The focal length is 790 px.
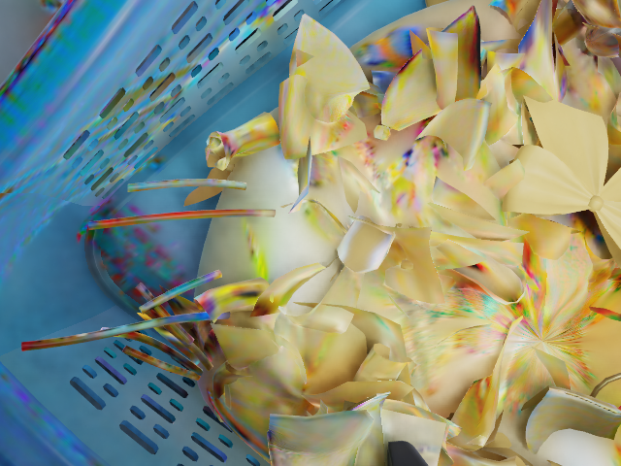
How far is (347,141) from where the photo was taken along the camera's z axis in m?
0.168

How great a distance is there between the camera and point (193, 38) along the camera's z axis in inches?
6.92

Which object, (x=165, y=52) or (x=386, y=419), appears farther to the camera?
(x=165, y=52)

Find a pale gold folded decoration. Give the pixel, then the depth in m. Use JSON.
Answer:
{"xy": [555, 416], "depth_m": 0.157}

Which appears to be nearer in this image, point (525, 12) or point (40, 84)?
point (40, 84)

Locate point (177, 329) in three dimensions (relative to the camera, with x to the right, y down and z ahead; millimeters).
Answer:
(-27, 19, 158)

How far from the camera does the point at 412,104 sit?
0.543 feet

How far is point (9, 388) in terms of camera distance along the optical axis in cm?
14.9

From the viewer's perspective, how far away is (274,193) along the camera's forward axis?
0.168 m

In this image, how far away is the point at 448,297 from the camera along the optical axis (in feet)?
0.553

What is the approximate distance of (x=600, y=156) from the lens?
16.4cm

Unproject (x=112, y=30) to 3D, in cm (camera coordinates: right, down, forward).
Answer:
(-3.8, -3.9, 15.3)

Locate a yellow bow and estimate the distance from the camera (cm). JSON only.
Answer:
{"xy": [576, 148], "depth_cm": 16.5}

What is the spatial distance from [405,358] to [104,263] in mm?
98

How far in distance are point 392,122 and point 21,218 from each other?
8.2 centimetres

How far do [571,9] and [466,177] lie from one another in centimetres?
5.1

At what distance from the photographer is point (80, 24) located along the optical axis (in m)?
0.153

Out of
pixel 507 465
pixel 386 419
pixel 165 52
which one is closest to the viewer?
pixel 386 419

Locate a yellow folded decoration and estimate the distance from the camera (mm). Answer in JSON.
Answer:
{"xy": [315, 99], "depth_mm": 166}

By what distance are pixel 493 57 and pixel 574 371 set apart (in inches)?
2.68
